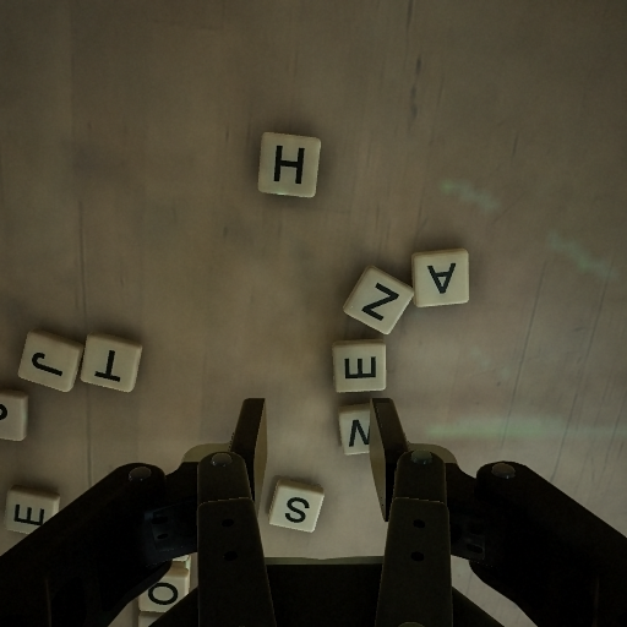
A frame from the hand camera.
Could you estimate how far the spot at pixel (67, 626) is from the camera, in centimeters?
about 11.2 centimeters
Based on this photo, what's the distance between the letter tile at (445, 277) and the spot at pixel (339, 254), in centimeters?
about 3.7 centimeters
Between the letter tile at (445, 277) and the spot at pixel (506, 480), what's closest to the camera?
the spot at pixel (506, 480)
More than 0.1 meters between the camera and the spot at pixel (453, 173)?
yep
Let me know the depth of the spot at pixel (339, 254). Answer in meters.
about 0.191 meters
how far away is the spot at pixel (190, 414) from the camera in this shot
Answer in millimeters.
about 209 millimeters
